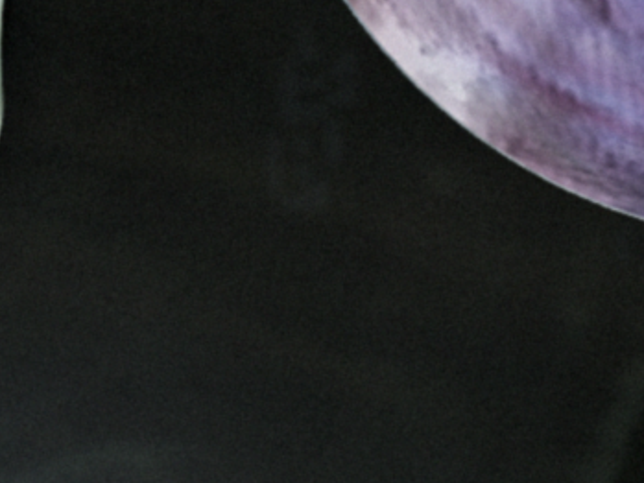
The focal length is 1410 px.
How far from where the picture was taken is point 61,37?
219mm

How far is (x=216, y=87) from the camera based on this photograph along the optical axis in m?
0.23

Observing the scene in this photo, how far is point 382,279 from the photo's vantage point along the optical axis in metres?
0.24

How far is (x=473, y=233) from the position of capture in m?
0.24

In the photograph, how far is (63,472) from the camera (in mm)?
253

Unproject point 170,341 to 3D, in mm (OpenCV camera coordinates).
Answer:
(-26, 18, 244)

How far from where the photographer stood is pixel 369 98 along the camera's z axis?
0.23m

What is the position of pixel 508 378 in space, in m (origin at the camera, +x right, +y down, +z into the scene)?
(0.033, 0.024, 0.252)

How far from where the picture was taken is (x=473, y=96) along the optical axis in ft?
0.59

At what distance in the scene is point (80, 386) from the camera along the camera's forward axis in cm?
24.6

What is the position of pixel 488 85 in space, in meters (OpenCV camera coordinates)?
(0.021, -0.019, 0.179)

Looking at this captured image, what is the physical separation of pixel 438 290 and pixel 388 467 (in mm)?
37

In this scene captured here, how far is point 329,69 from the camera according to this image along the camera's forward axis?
0.23 metres
